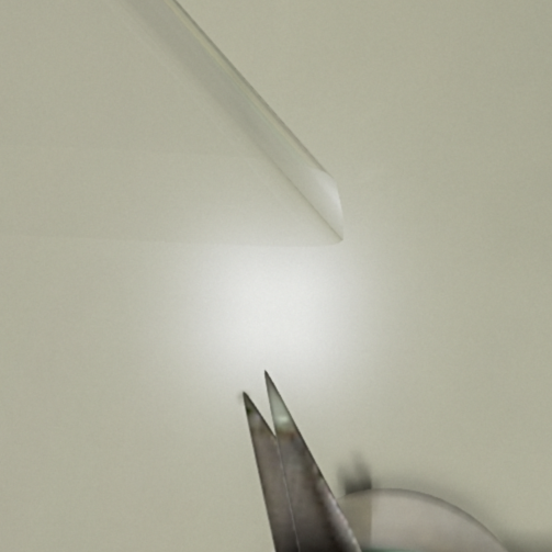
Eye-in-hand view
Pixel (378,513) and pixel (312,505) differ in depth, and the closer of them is pixel (312,505).
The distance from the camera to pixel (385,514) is 184 millimeters.
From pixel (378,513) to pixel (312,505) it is 61 millimeters.
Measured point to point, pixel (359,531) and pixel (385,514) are 25 millimeters apart.
